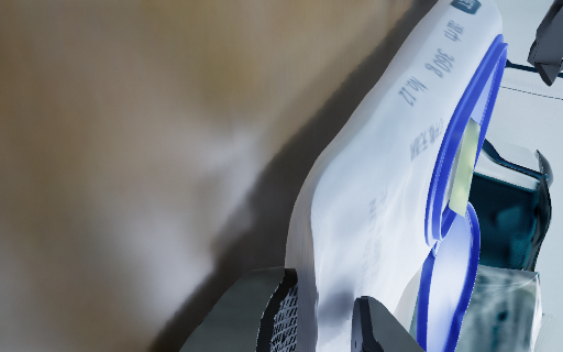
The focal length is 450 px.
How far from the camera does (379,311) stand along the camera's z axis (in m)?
0.11

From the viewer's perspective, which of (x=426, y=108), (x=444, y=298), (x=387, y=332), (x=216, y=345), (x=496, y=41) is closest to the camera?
(x=216, y=345)

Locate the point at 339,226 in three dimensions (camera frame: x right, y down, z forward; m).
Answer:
(0.013, 0.011, 0.098)

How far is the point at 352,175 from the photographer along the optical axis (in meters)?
0.10

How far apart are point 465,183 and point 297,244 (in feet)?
0.37

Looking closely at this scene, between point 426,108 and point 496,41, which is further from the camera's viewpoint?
point 496,41

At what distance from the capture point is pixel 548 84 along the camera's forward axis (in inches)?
10.71

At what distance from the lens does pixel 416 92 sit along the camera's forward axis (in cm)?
12.8

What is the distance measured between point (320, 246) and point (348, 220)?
1.4cm

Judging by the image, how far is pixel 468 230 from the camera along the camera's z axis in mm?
274

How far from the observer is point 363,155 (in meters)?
0.10

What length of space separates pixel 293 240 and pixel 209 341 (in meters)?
0.03

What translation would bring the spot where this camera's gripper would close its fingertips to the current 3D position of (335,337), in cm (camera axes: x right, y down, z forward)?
(0.4, 1.1, 0.2)

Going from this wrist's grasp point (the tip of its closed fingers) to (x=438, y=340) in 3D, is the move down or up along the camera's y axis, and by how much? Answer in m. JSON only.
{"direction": "down", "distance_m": 0.050}

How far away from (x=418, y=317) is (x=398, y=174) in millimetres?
110

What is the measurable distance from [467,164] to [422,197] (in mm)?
50

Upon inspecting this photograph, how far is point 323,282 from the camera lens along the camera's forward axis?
0.10 metres

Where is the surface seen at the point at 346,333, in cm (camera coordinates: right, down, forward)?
(1.9, 4.5, 12.8)

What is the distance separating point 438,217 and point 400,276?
2.5 centimetres

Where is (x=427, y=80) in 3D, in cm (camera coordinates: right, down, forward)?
(4.3, -2.8, 13.4)

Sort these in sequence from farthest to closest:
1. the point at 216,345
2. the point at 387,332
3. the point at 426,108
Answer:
the point at 426,108 > the point at 387,332 > the point at 216,345

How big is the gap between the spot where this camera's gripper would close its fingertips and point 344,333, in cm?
1.3

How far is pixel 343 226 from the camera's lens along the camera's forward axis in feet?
0.33

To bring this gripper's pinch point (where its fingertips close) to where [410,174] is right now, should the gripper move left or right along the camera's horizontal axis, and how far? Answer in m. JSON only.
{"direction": "right", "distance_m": 0.026}

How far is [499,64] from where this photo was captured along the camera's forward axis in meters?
0.21

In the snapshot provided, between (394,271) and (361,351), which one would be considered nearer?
(361,351)

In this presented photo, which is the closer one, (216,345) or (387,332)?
(216,345)
